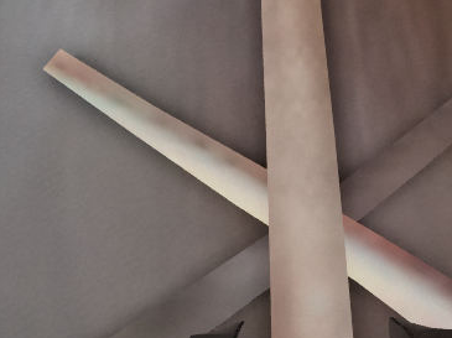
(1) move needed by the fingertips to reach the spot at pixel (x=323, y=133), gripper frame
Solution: The move is 0.2in to the right, 2.3in up and 2.5in forward.
